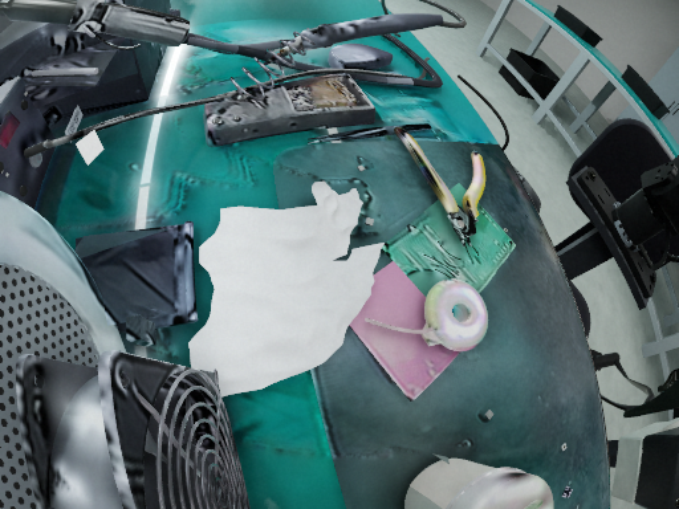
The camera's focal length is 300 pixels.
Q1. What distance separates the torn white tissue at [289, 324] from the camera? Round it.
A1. 7 inches.

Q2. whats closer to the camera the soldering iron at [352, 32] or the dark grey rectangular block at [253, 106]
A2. The soldering iron.

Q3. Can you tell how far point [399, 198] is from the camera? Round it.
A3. 9 inches.

